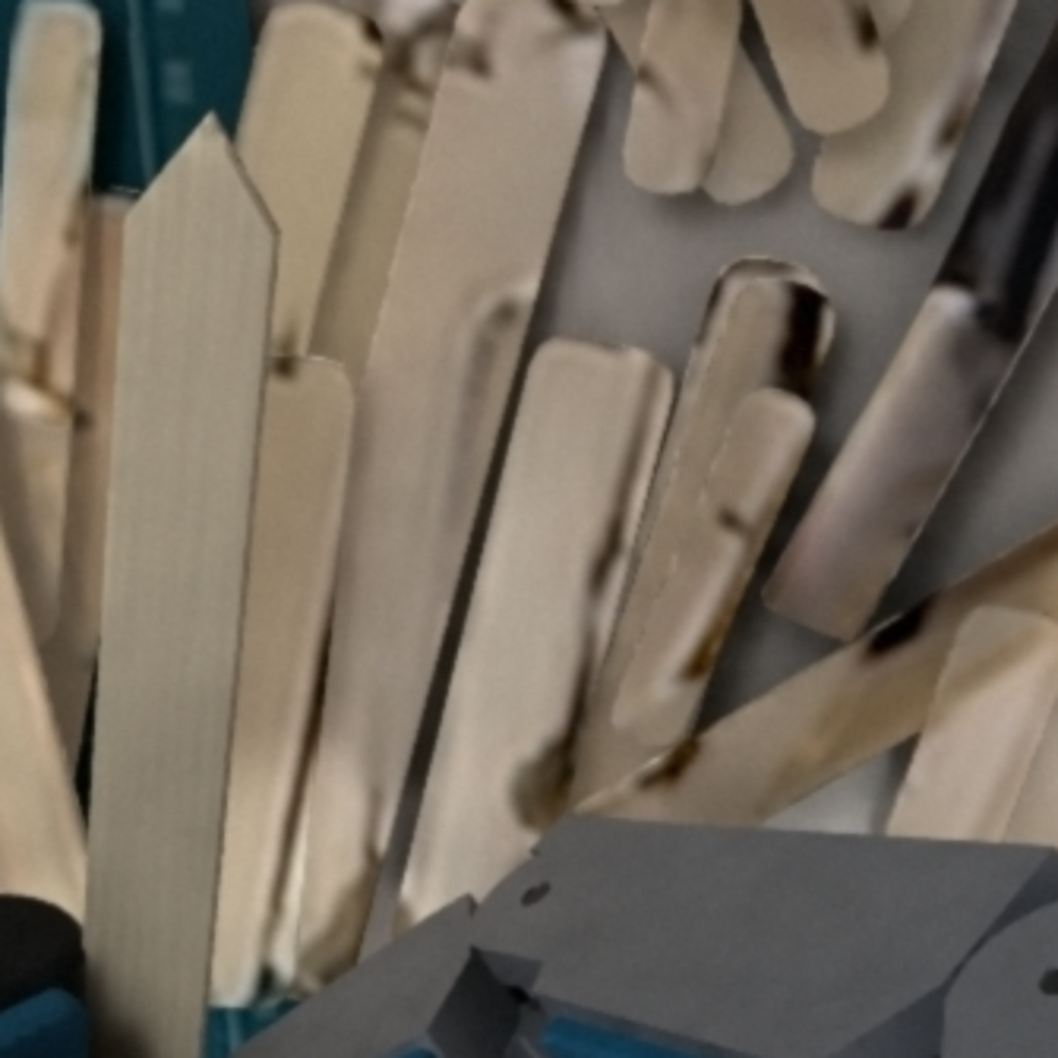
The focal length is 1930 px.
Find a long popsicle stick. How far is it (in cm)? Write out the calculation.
Position in the image: (162, 889)
Endpoints: (98, 691), (236, 699)
Size in pixels = √((236 - 98)² + (699 - 691)²) = 138 px
Physical size ≈ 1.1 cm
Depth = focal length × physical size / size in pixels = 1930 × 1.1 / 138 = 15.4 cm
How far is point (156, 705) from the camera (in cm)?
15.8
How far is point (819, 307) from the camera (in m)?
0.222
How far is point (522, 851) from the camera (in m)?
0.242
